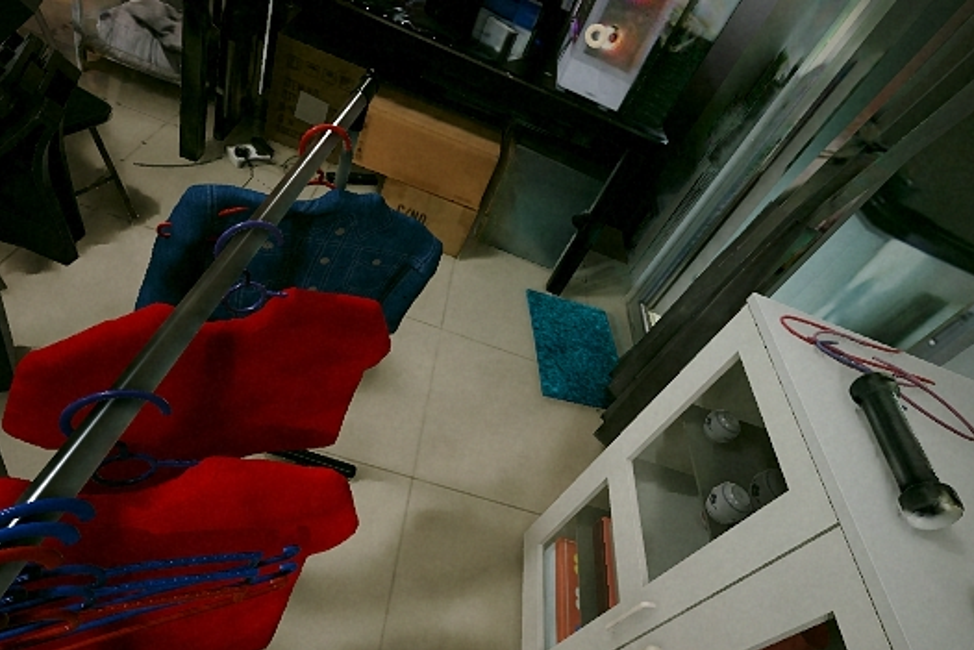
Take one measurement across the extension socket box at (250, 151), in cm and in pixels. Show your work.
Physical size ≈ 17.5 cm
Edges: (227, 156), (271, 148)
Size in pixels = √((271 - 227)² + (156 - 148)²) = 45 px
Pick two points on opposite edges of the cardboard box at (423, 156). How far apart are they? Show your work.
Physical size ≈ 31.0 cm
Edges: (413, 186), (443, 105)
Size in pixels = √((443 - 413)² + (186 - 105)²) = 86 px
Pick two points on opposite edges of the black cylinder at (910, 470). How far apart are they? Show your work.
Physical size ≈ 20.9 cm
Edges: (859, 376), (942, 527)
Size in pixels = √((942 - 859)² + (527 - 376)²) = 172 px
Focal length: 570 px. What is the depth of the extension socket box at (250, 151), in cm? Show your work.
Depth = focal length × physical size / size in pixels = 570 × 17.5 / 45 = 221.7 cm
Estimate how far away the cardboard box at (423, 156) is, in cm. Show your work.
Depth = focal length × physical size / size in pixels = 570 × 31.0 / 86 = 205.5 cm
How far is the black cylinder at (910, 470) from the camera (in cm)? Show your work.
Depth = focal length × physical size / size in pixels = 570 × 20.9 / 172 = 69.3 cm
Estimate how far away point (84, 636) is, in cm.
59.3
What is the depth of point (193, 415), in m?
0.66
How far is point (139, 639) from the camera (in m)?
0.67
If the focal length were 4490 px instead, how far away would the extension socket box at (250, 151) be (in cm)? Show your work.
Depth = focal length × physical size / size in pixels = 4490 × 17.5 / 45 = 1746.1 cm
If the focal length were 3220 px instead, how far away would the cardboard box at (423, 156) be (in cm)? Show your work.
Depth = focal length × physical size / size in pixels = 3220 × 31.0 / 86 = 1160.7 cm
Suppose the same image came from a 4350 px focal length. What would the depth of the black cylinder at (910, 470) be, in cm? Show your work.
Depth = focal length × physical size / size in pixels = 4350 × 20.9 / 172 = 528.6 cm
